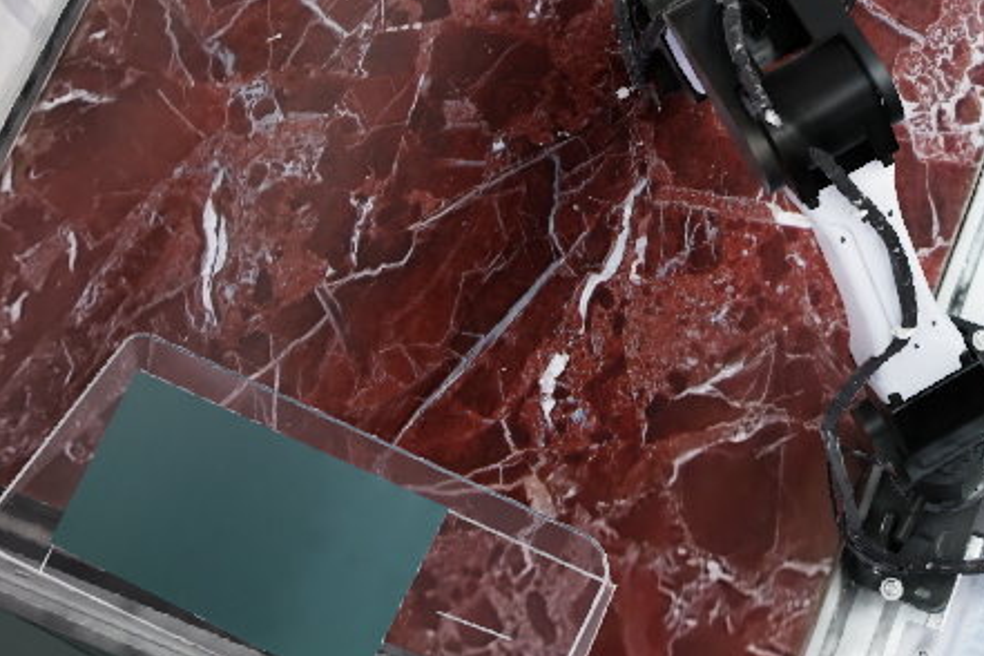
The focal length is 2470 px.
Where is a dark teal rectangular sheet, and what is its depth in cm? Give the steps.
Pixel: (157, 474)
Opposite edges: (96, 449), (402, 602)
Span in the image = sqrt((402 - 96)^2 + (602 - 449)^2) = 342 px
Real span ≈ 20.6 cm
Distance = focal length * real span / span in the image = 2470 * 20.6 / 342 = 148.8 cm
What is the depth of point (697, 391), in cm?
175.9
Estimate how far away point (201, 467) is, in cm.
142.9
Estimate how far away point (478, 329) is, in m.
1.797
